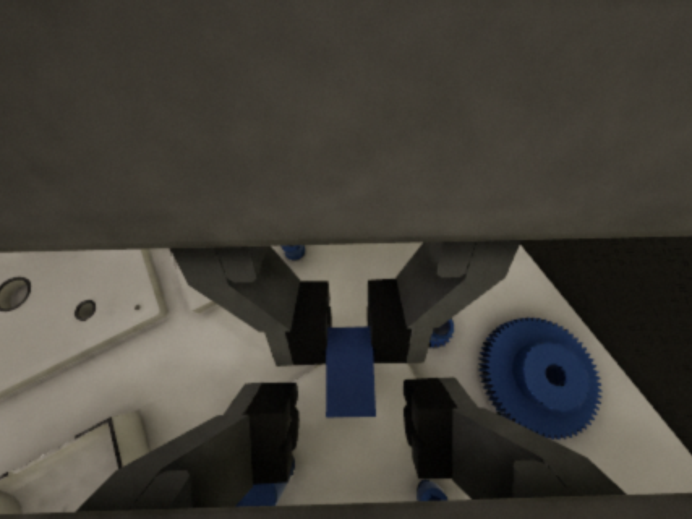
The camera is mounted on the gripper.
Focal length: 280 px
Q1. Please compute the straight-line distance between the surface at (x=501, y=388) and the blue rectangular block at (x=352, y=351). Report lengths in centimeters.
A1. Straight line: 12.4 centimeters.

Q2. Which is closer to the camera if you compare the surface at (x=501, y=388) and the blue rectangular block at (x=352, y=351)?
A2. The blue rectangular block at (x=352, y=351), it seems.

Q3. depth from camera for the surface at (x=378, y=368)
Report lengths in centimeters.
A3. The camera is 15.2 centimeters from the surface at (x=378, y=368).

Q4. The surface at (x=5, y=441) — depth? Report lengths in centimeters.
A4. Estimated at 15.6 centimeters.

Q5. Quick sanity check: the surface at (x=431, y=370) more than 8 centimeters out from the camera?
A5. yes

